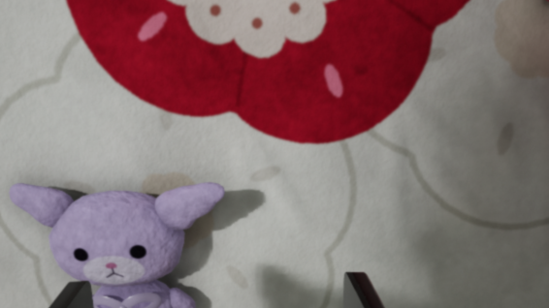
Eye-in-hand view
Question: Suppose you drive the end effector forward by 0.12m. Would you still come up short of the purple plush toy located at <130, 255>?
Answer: No

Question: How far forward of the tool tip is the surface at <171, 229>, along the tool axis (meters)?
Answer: Roughly 0.064m.

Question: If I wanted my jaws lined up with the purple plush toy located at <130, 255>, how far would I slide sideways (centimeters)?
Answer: That's 4.8cm left.

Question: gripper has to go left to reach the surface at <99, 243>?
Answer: Yes

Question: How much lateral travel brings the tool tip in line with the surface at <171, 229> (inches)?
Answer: Roughly 1.1in left.

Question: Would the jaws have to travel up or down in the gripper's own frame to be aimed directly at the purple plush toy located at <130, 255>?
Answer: The gripper should go down.

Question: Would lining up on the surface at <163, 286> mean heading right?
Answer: No

